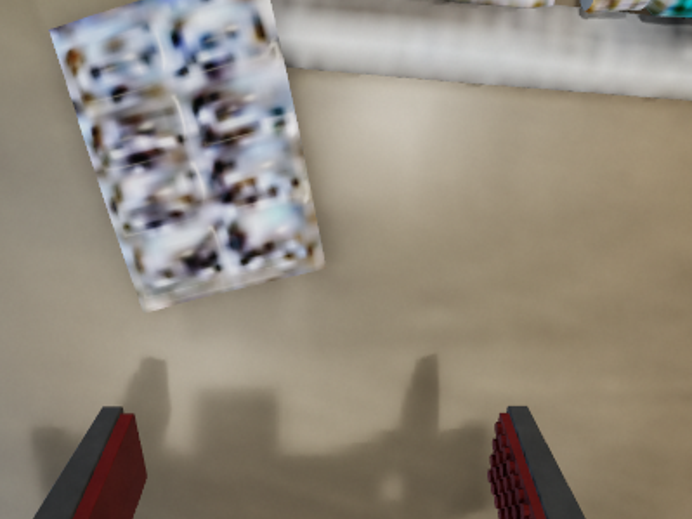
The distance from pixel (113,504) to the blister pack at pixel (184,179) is 10.7 centimetres.
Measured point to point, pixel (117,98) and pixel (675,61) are 18.1 centimetres apart.
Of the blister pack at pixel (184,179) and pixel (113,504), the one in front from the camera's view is pixel (113,504).
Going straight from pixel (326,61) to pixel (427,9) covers 3.6 centimetres.
